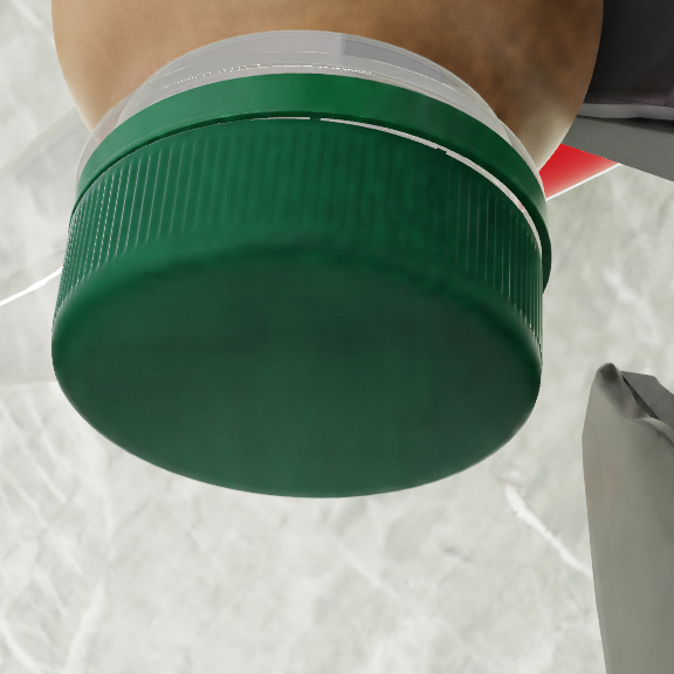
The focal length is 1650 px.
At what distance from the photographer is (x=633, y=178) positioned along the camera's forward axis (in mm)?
378

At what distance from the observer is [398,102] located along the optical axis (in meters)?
0.125

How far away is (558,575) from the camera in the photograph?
1.282ft

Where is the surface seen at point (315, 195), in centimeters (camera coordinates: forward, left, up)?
(11.9, 0.2, 1.0)

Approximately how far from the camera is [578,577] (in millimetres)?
390

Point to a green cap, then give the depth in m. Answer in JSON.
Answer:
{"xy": [288, 298], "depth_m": 0.122}

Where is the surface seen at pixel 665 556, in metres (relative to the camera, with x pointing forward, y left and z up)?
(0.119, -0.023, -0.016)

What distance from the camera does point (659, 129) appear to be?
0.153m

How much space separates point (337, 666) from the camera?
0.399 metres

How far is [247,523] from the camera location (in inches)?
15.65

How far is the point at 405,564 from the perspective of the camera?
0.394 metres

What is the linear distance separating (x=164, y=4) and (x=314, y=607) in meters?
0.278
